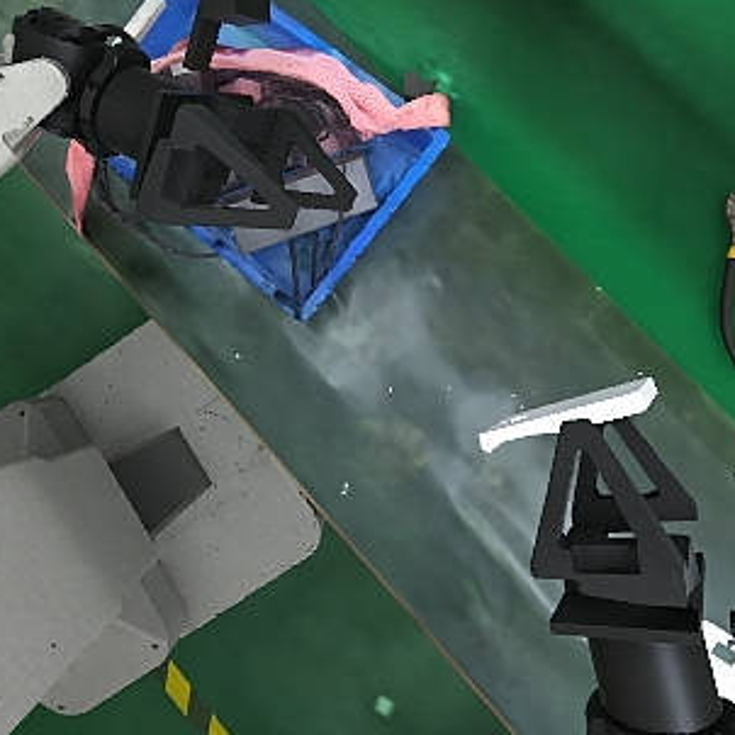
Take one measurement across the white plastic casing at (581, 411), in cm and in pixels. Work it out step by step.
Real span ≈ 9.7 cm
Edge pixels: (479, 440), (656, 391)
Span in pixels = sqrt((656 - 479)^2 + (440 - 391)^2) = 184 px
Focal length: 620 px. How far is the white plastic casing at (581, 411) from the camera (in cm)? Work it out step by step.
Depth = focal length * real span / span in pixels = 620 * 9.7 / 184 = 32.7 cm
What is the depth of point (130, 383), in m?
1.132
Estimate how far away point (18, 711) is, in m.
0.444
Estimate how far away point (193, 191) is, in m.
0.345
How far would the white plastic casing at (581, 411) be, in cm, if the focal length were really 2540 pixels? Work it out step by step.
Depth = focal length * real span / span in pixels = 2540 * 9.7 / 184 = 133.9 cm
